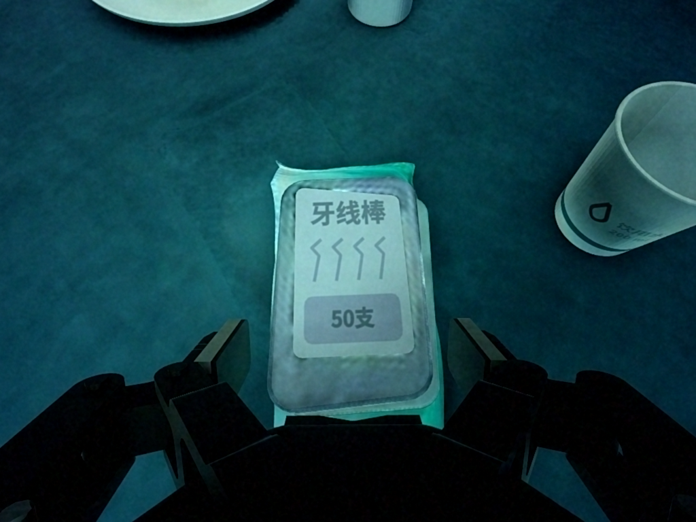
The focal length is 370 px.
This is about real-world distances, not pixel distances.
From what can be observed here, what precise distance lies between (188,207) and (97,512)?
188 millimetres

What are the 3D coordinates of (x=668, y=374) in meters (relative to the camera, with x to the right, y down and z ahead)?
(0.178, 0.063, 0.206)

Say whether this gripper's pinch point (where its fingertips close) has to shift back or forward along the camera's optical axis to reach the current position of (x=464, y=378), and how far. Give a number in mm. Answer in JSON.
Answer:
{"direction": "back", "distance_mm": 23}

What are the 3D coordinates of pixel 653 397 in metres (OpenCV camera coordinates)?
(0.166, 0.074, 0.202)

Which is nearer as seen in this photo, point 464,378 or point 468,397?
point 468,397

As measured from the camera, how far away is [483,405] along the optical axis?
79mm

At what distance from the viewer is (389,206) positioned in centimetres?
16.4

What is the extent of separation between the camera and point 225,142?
0.860 ft

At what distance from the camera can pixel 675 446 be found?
74mm

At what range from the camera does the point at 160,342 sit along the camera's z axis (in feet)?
0.69

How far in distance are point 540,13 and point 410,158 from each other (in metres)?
0.20

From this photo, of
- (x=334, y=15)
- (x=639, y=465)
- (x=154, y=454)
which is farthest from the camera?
(x=334, y=15)

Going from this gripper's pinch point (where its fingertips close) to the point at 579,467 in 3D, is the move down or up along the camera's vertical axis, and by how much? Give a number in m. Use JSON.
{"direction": "down", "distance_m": 0.022}

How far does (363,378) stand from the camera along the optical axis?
0.14 m

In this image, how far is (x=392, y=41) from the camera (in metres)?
0.30

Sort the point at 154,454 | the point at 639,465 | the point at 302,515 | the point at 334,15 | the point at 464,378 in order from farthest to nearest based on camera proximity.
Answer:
the point at 334,15, the point at 154,454, the point at 464,378, the point at 639,465, the point at 302,515

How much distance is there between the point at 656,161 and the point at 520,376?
0.20 m

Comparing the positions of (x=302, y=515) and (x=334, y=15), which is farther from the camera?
(x=334, y=15)

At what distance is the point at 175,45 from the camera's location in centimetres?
29.8

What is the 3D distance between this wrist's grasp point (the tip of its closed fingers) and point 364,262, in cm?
3.1

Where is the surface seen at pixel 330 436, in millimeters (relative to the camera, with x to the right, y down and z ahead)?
(-4, 37, 78)

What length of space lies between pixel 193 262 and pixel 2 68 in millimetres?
234

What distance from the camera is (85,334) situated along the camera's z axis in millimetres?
210

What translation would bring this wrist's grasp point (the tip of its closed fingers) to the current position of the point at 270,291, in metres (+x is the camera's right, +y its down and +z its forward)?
(-0.047, -0.013, 0.069)

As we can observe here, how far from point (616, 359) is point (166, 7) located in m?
0.41

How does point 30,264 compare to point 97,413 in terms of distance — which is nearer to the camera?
point 97,413

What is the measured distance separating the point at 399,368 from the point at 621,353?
0.15 metres
